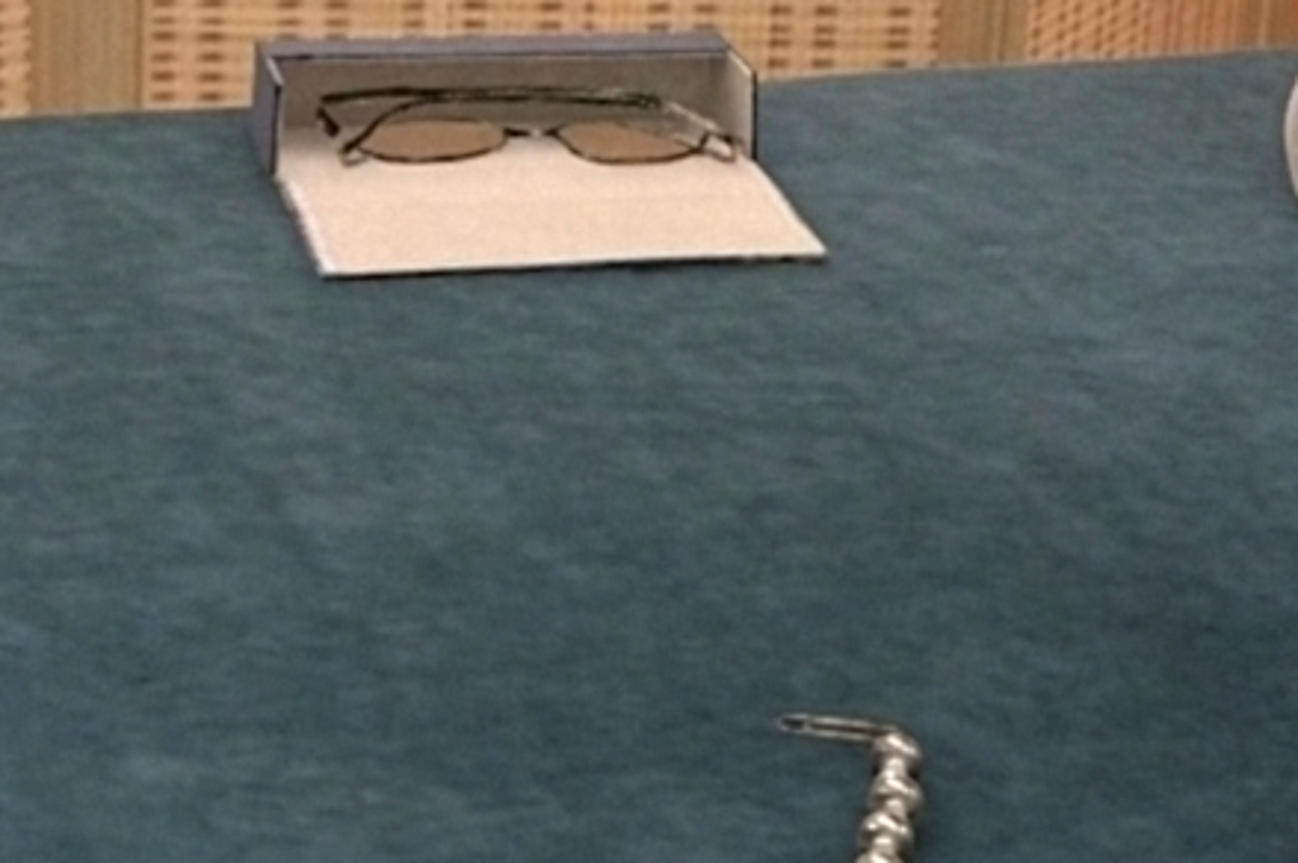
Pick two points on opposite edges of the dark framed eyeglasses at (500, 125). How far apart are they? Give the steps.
Actual size ≈ 13.0 cm
Edges: (322, 127), (711, 123)
Size in pixels = sqrt((711 - 322)^2 + (127 - 123)^2) = 389 px
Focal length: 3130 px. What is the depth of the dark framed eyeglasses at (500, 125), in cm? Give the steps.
Depth = focal length * actual size / size in pixels = 3130 * 13.0 / 389 = 104.6 cm
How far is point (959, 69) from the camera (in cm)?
117.4
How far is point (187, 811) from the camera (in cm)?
63.7
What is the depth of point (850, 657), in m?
0.71
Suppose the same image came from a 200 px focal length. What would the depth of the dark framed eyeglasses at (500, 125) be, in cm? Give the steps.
Depth = focal length * actual size / size in pixels = 200 * 13.0 / 389 = 6.7 cm
